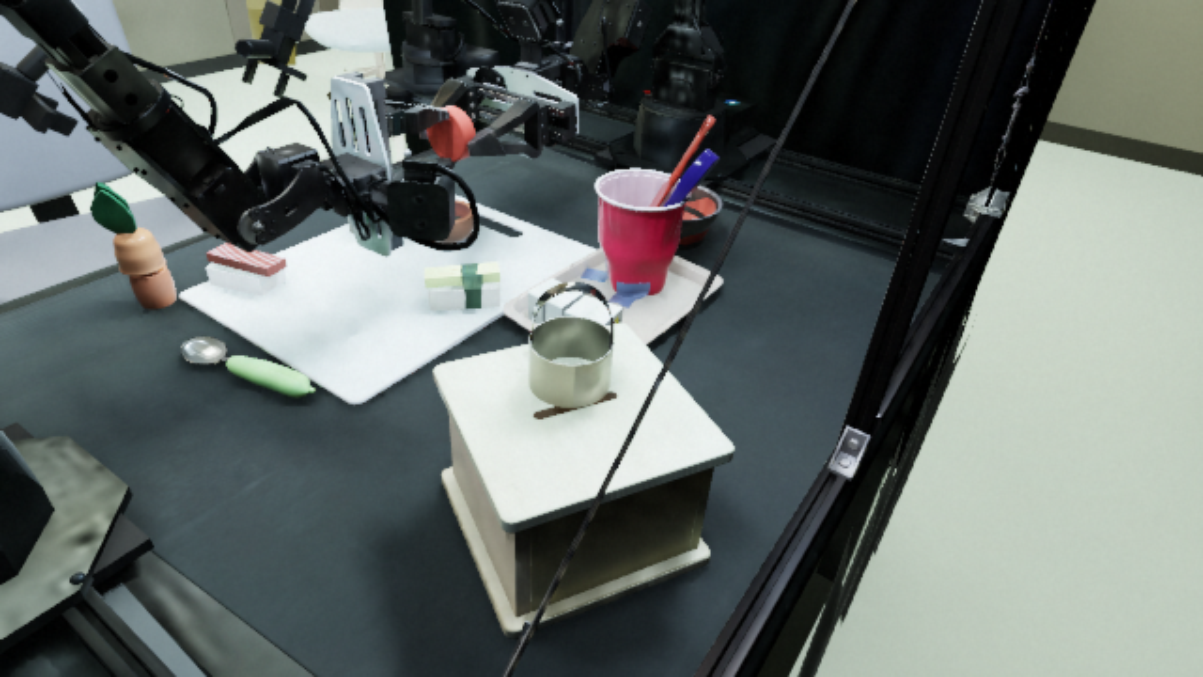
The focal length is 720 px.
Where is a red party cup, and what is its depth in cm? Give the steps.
Position in the image: (623, 224)
Edges: (597, 227), (676, 248)
Size in pixels = √((676 - 597)² + (248 - 227)²) = 82 px
Physical size ≈ 8.5 cm
Distance = focal length × physical size / size in pixels = 720 × 8.5 / 82 = 74.6 cm
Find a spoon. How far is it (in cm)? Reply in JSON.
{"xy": [282, 380], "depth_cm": 60.8}
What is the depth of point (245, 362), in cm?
62.7
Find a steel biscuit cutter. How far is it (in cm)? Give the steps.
Position in the image: (559, 382)
Edges: (571, 282), (571, 408)
Size in pixels = 408 - 282 = 126 px
Physical size ≈ 8.1 cm
Distance = focal length × physical size / size in pixels = 720 × 8.1 / 126 = 46.3 cm
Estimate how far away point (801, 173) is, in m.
1.113
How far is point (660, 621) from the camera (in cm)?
46.1
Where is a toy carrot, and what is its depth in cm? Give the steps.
Position in the image: (130, 237)
Edges: (101, 182), (147, 274)
Size in pixels = √((147 - 101)² + (274 - 182)²) = 103 px
Physical size ≈ 9.2 cm
Distance = focal length × physical size / size in pixels = 720 × 9.2 / 103 = 64.3 cm
